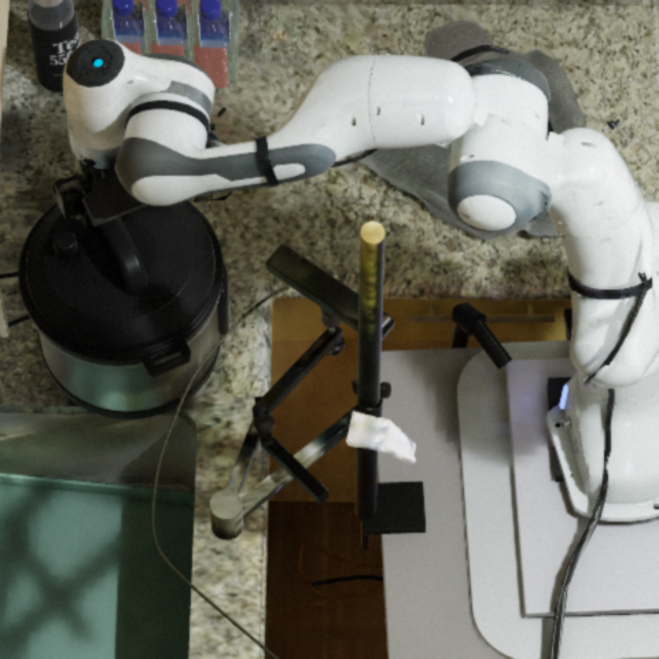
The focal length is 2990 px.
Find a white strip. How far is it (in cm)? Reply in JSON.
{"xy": [364, 429], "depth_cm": 369.3}
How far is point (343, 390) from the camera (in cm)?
450.1
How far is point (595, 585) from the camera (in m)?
3.92
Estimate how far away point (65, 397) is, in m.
4.11
